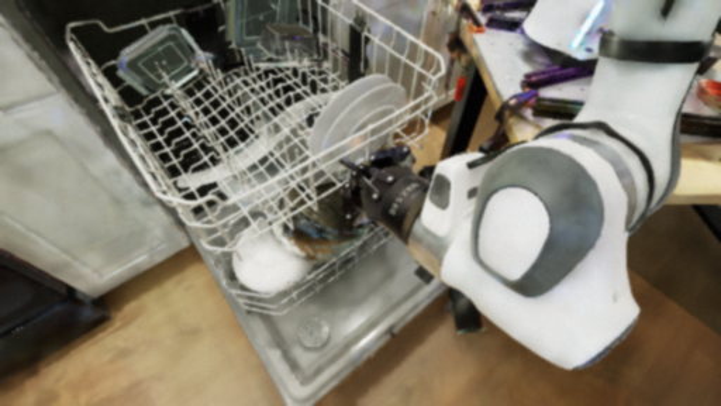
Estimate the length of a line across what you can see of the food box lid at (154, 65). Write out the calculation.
True size ≈ 16.4 cm
Edge pixels: (128, 83), (192, 40)
Size in pixels = √((192 − 128)² + (83 − 40)²) = 77 px
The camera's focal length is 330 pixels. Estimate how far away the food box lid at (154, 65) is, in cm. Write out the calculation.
Depth = focal length × true size ÷ size in pixels = 330 × 16.4 ÷ 77 = 70.3 cm
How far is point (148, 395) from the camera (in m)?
0.934
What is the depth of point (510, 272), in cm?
23.8
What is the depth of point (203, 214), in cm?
104.3
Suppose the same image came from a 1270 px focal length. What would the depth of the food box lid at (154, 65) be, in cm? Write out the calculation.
Depth = focal length × true size ÷ size in pixels = 1270 × 16.4 ÷ 77 = 270.5 cm
